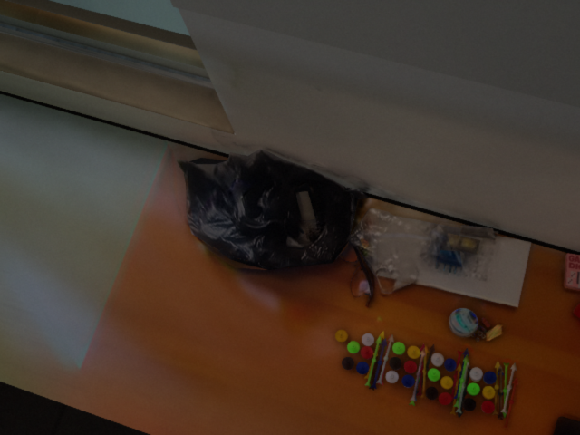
the black plastic bag @ (223, 198) distance from viewpoint:
5.9ft.
distance between the clear eyeglasses @ (361, 285) and the black plastic bag @ (223, 198):
1.1ft.
depth at the blue white ball @ (465, 324):
5.6ft.
the small blue item pack @ (454, 255) camera depth:
5.8ft.
sensor-to-clear plastic bag @ (407, 243) distance:
5.8ft.
point (370, 367) observed depth:
5.7ft.
estimated depth of the clear eyeglasses @ (361, 285):
5.8ft.
